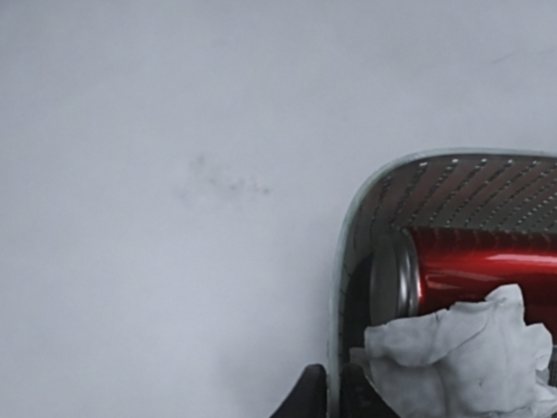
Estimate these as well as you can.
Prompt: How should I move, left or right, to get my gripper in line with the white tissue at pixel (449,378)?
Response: right

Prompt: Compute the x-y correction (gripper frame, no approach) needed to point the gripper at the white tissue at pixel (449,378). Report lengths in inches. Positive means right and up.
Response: (1.8, -0.5)

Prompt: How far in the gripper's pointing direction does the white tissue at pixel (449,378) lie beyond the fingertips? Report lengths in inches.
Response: 0.9

